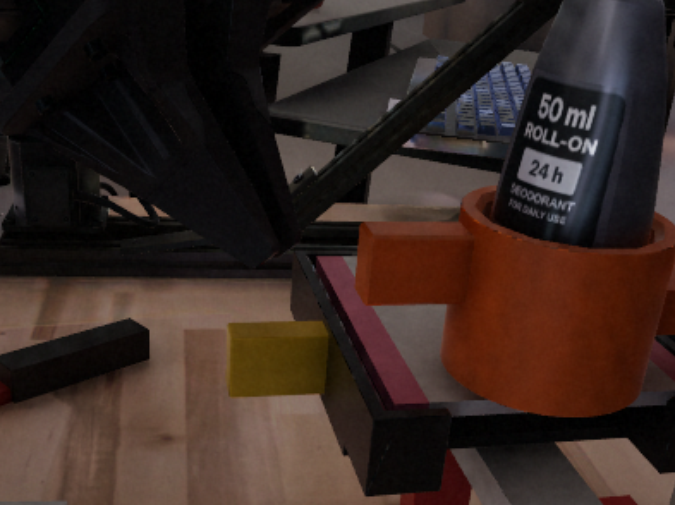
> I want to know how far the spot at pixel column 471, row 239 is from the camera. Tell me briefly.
Looks like 23.3 cm.
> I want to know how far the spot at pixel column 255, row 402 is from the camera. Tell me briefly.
Looks like 47.4 cm.
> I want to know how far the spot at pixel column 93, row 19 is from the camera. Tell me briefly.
Looks like 21.6 cm.
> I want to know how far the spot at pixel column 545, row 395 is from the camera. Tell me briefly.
Looks like 23.0 cm.
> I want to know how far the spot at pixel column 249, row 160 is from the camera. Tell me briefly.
Looks like 26.1 cm.
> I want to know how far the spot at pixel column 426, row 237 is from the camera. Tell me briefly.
Looks like 23.0 cm.
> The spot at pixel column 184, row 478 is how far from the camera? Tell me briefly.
Somewhere near 40.5 cm.
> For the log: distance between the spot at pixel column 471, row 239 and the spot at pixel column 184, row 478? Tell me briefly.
Around 23.0 cm, point to point.
